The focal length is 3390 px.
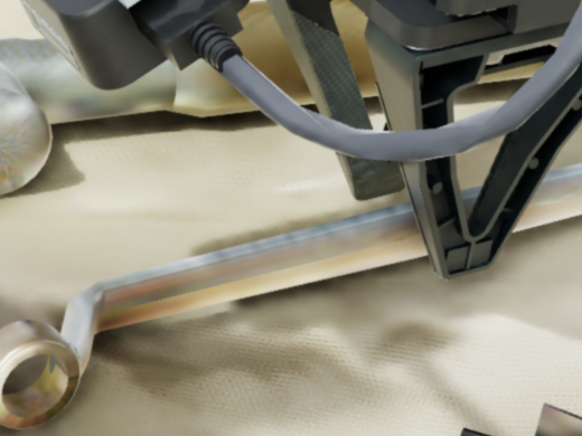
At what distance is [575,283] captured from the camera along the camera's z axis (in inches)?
31.73

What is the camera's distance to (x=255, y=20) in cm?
85.4

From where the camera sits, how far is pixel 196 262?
2.524ft

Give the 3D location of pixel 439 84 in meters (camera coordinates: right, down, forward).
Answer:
(0.032, -0.029, 0.739)

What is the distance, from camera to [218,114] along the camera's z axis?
86.1cm

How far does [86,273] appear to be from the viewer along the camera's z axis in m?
0.80

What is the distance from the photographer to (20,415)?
737mm

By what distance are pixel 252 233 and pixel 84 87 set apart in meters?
0.06

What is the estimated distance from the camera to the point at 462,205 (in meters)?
0.77

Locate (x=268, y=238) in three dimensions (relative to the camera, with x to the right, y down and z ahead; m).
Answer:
(-0.005, 0.005, 0.779)

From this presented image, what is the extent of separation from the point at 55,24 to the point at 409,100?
78 mm

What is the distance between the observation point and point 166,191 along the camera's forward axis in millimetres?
832
